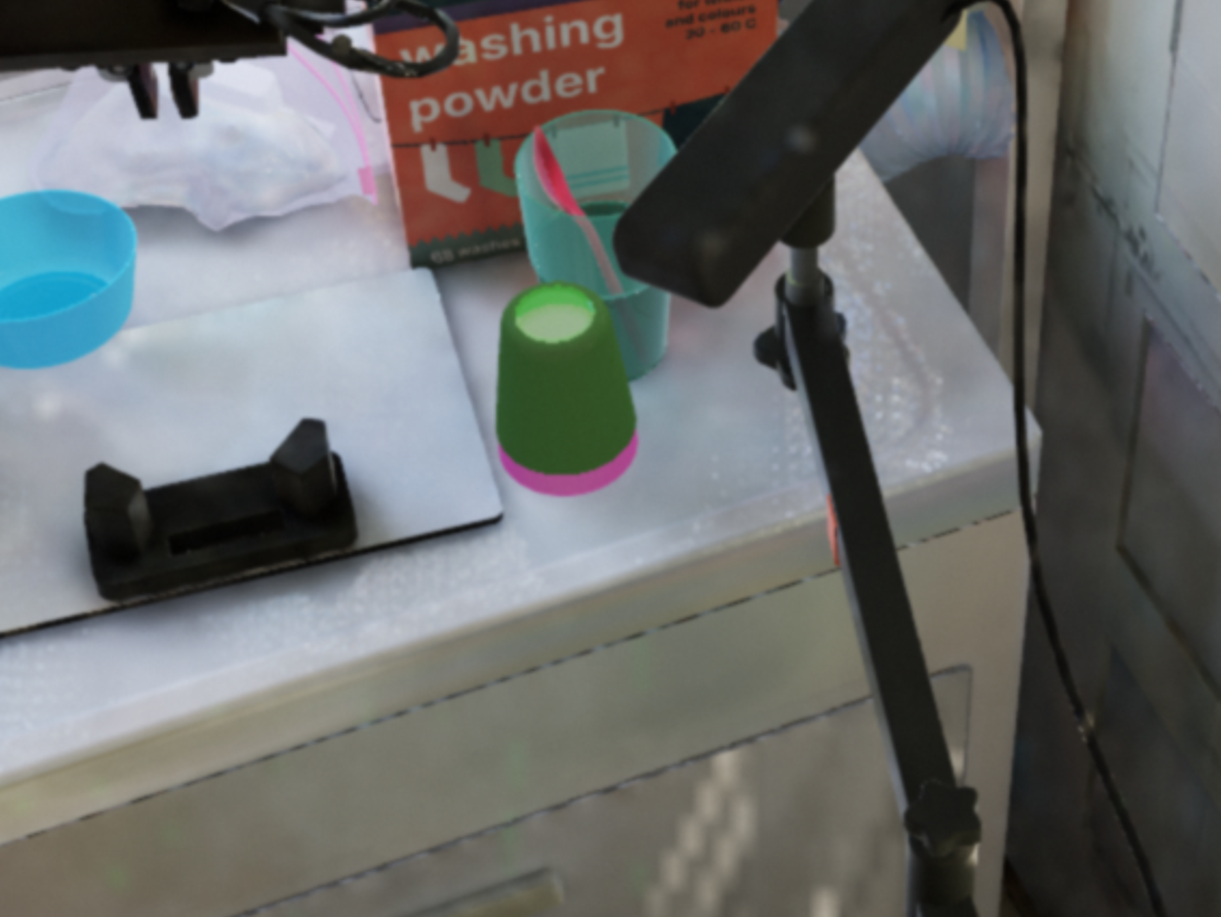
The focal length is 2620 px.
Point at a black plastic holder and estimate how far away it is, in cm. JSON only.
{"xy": [188, 508], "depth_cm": 138.7}
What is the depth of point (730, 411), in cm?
146.2
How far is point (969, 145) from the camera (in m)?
1.698
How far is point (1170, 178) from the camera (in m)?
1.573
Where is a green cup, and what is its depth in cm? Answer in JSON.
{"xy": [570, 329], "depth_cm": 136.4}
